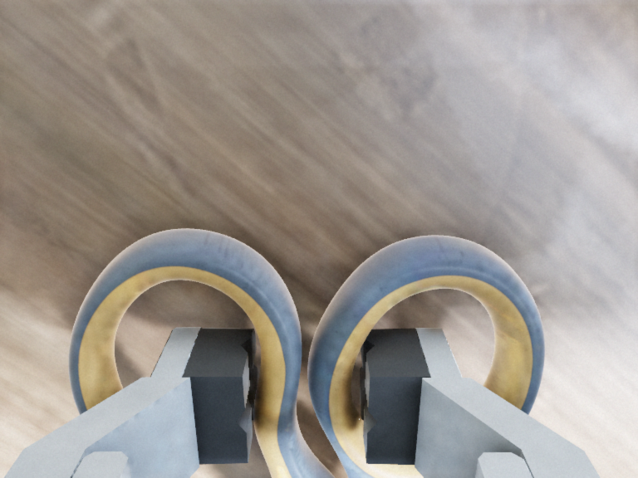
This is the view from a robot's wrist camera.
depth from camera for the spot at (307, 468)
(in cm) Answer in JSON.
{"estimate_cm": 10.2}

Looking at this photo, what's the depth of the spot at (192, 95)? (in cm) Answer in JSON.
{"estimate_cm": 10.2}

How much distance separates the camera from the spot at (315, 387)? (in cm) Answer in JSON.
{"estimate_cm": 9.3}

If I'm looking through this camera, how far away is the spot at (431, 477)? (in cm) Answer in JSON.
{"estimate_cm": 8.7}

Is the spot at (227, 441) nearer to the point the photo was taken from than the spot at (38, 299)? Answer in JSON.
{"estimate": true}

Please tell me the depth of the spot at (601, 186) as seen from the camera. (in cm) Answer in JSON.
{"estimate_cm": 10.9}

